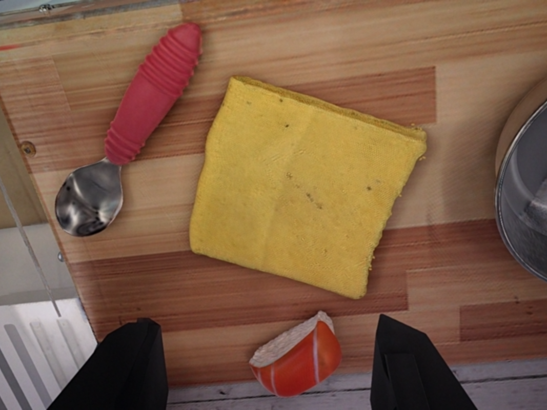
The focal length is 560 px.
In the depth comparison of the point at [268, 225] and the spoon at pixel [171, 66], the closer one is the spoon at pixel [171, 66].
The distance between the lens and the point at [113, 343] is 13 cm.
A string stretched from the spoon at pixel [171, 66] to the yellow cloth at pixel [315, 167] would measure 8 cm.
The estimated depth of the yellow cloth at pixel [315, 167] from the camera is 28 cm.
The estimated distance from the point at [113, 343] to the point at [398, 237] is 22 cm.
The camera is separated from the point at [221, 257] by 31 cm.
